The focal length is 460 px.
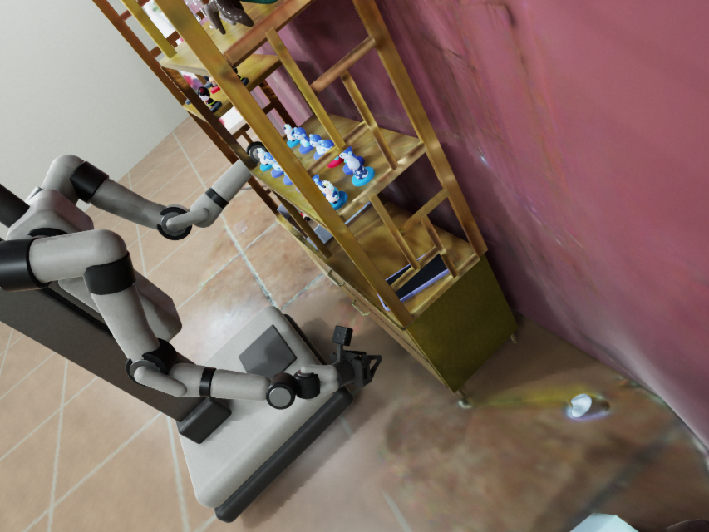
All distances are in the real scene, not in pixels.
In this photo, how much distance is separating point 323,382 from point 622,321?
61.0cm

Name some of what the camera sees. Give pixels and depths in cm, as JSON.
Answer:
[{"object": "figurine", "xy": [357, 178], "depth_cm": 82.8}]

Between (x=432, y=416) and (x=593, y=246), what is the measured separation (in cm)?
70.3

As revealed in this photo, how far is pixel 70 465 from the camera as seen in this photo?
6.256 feet

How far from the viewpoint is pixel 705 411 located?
28.33 inches

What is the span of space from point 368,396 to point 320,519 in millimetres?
347

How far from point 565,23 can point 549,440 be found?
2.931ft

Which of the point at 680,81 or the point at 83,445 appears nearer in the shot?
the point at 680,81

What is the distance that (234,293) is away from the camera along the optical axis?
2102 mm

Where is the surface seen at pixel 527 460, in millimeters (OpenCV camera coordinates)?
(388, 435, 1031)

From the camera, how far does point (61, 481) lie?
1.86m

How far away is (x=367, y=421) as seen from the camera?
1307mm

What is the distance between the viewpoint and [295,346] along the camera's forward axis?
137.3cm

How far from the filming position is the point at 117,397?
204.8 centimetres

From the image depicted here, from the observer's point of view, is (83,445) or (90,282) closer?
(90,282)

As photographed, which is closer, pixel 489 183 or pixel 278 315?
pixel 489 183

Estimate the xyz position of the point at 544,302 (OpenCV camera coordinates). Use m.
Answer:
(0.446, 0.087, 1.078)

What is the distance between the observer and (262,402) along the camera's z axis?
1.29m
